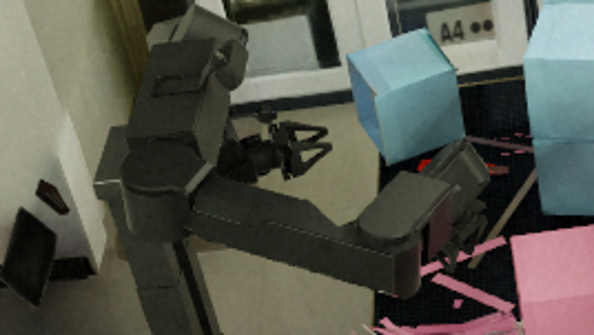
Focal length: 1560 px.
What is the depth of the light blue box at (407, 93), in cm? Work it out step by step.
Physical size ≈ 21.5 cm
Edge pixels: (389, 40), (427, 150)
Size in the image = √((427 - 389)² + (150 - 40)²) = 116 px
Depth = focal length · physical size / size in the image = 1560 · 21.5 / 116 = 289.1 cm
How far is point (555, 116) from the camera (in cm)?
250.5
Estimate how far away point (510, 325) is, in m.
2.431
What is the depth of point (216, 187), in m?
2.291
